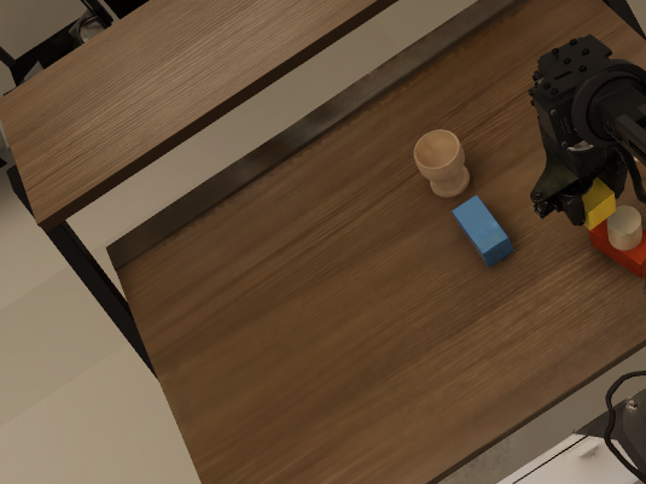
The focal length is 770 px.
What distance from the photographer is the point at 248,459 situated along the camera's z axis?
0.752 meters

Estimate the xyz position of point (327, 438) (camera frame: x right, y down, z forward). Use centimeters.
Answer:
(0.4, 18.8, 72.9)

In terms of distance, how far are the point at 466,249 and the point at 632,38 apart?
0.298 m

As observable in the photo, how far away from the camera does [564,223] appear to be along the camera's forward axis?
29.12 inches

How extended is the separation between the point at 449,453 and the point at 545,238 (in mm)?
230

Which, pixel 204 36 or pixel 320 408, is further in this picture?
pixel 204 36

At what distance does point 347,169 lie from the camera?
2.872 feet

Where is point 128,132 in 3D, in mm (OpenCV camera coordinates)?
(-195, -110, 832)

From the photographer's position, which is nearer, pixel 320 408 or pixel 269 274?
pixel 320 408

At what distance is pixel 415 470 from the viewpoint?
26.80 inches

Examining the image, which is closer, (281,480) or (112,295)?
(281,480)

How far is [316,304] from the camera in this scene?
806 millimetres

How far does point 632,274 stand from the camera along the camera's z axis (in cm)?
68.8

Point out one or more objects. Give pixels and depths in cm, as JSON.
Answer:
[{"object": "blue block", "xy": [490, 234], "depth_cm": 73.1}, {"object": "cup", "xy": [450, 178], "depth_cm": 77.3}, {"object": "natural wood cylinder", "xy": [618, 234], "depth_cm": 65.0}]

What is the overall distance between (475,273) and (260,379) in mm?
243

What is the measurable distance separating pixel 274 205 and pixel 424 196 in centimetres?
17.6

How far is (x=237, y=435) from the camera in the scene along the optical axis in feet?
2.524

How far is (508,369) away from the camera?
69.1 centimetres
